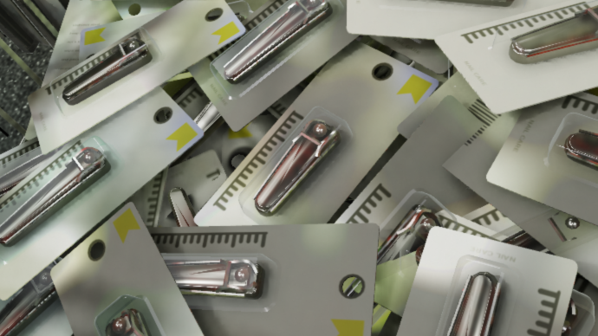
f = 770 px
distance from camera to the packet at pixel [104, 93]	40 cm.
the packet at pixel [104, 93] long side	12 cm.
